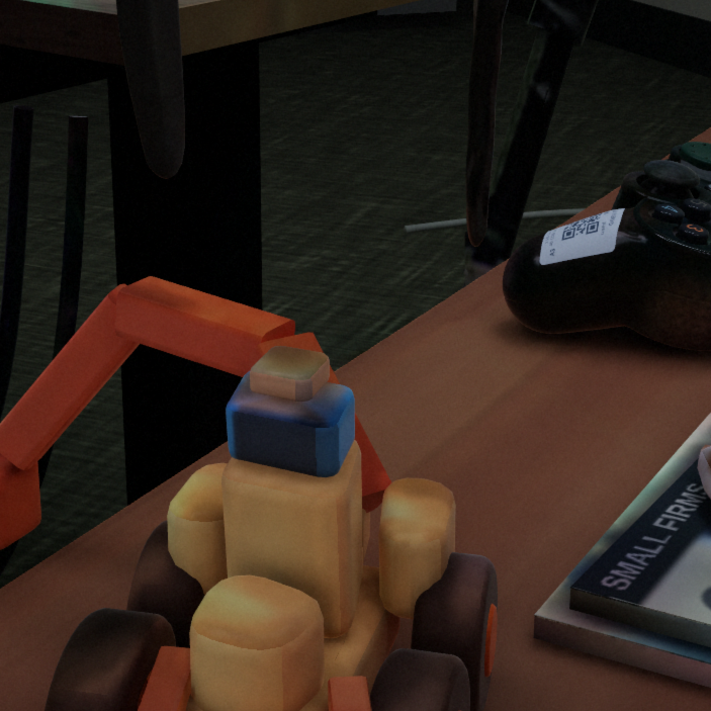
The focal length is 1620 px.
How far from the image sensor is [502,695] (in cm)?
33.9

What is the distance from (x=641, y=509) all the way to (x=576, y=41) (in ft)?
3.74

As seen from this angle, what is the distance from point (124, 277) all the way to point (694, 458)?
52.7cm

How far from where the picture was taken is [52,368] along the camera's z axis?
0.37 metres

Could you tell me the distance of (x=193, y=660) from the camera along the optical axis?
0.926 feet

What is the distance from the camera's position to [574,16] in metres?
1.48

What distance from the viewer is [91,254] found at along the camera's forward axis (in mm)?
2182

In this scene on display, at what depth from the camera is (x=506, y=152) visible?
4.881ft

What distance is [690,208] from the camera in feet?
1.75

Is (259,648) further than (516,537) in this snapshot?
No

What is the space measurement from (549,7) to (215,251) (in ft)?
2.24

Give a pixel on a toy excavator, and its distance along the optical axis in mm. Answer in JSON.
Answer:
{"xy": [237, 612], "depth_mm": 283}

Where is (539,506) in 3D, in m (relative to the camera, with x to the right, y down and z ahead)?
(0.048, 0.039, 0.422)

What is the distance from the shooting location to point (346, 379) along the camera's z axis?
50.5 centimetres

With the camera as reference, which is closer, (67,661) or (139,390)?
(67,661)

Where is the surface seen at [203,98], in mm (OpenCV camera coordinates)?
(-81, -137, 865)

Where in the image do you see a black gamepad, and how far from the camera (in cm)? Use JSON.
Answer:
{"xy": [692, 256], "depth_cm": 50.9}

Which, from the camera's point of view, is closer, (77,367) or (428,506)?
(428,506)

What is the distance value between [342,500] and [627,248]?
24.6cm
